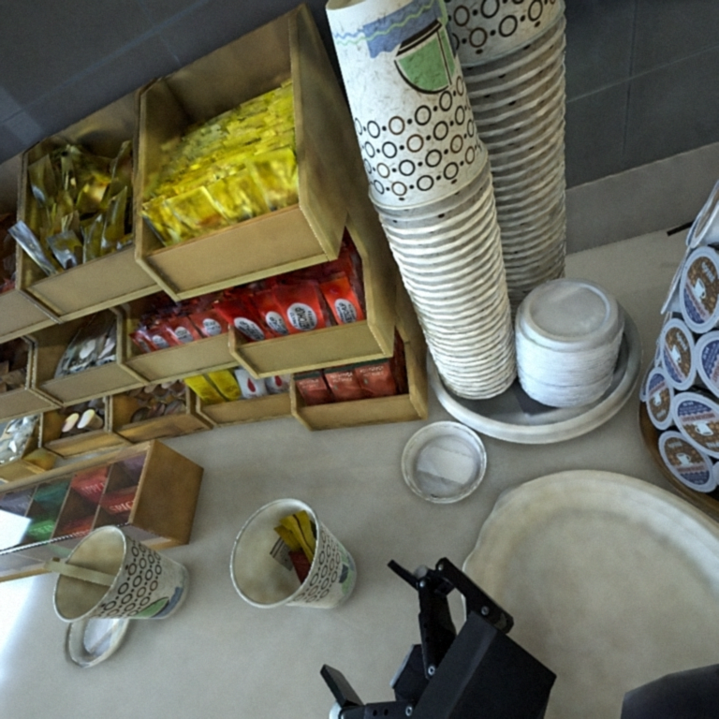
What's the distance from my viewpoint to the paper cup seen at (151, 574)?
About 17.4 inches.
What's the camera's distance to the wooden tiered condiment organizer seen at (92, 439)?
About 26.9 inches.
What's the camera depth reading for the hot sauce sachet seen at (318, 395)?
About 20.8 inches.
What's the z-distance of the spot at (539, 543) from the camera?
About 15.0 inches.
